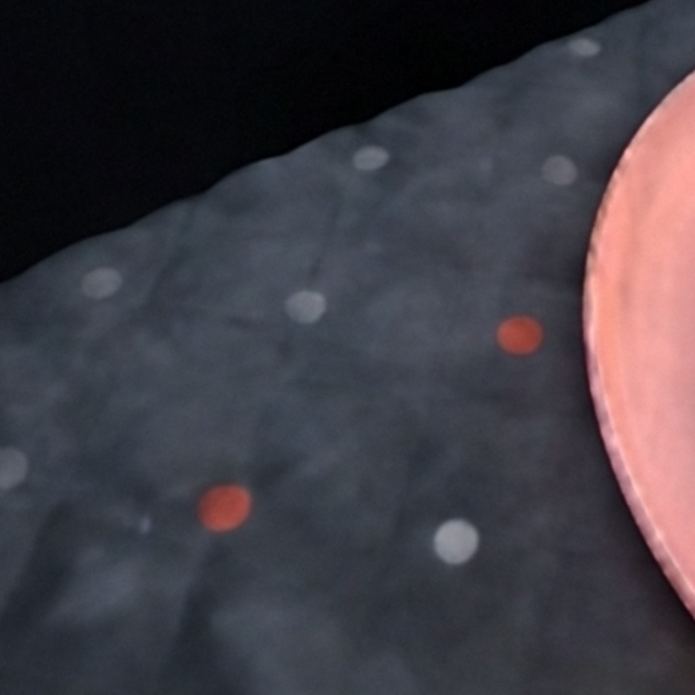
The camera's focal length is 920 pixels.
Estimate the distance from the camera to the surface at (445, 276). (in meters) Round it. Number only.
0.21
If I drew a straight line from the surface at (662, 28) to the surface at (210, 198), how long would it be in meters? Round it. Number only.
0.13
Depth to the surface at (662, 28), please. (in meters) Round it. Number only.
0.24
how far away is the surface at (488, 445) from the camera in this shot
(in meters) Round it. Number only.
0.18
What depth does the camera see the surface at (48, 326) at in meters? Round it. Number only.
0.21
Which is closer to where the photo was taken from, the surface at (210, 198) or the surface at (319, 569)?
surface at (319, 569)
